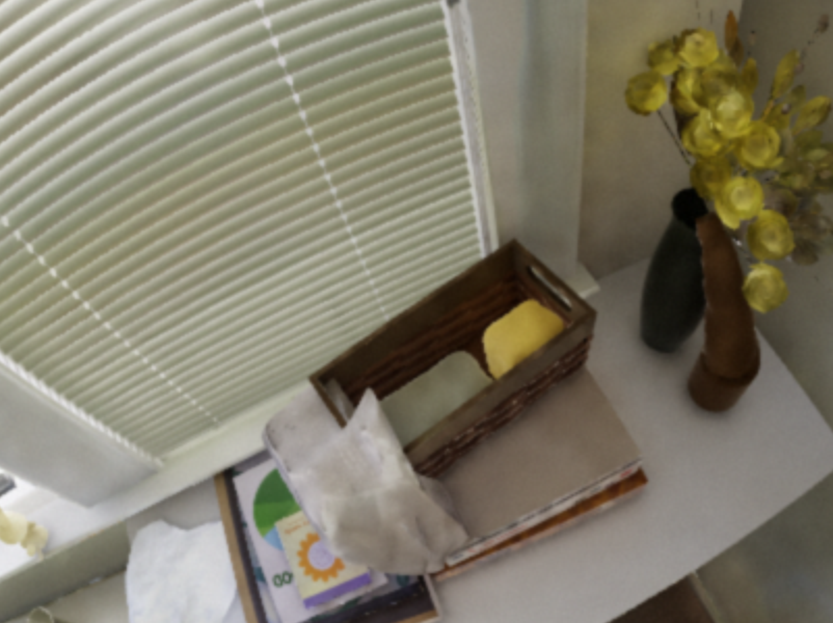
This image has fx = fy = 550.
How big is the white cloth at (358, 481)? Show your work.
Physical size ~ 24.8 cm
Endpoints: (295, 397), (427, 573)
Size in the image = sqrt((427 - 295)**2 + (573 - 397)**2) = 220 px
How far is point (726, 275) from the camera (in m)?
0.558
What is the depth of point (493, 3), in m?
0.394
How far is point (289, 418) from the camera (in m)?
0.587
